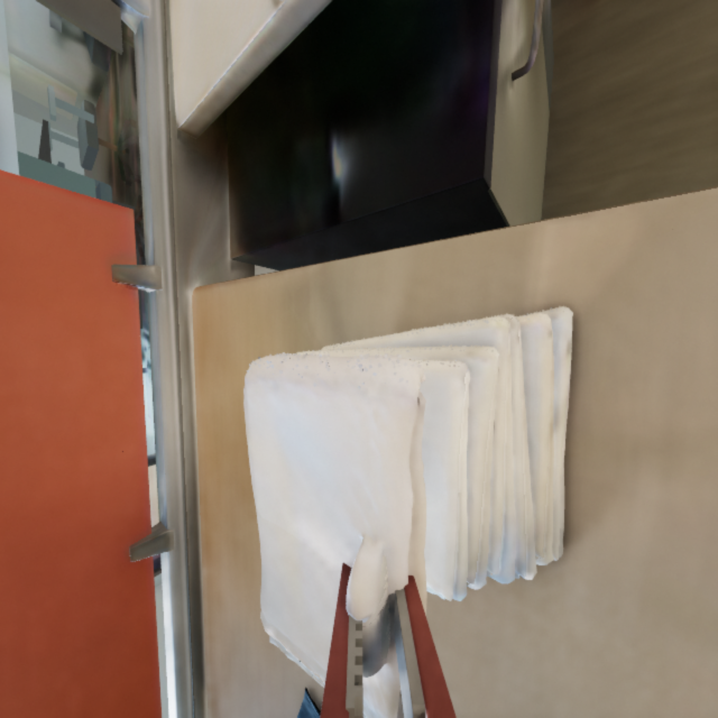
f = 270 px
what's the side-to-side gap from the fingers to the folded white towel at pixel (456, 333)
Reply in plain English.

Close to 0.061 metres to the right.

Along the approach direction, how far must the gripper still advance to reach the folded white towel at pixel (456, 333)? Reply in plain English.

0.091 metres in the pointing direction.

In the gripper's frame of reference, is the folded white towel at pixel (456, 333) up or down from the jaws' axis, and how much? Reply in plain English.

Approximately 0.097 metres up.

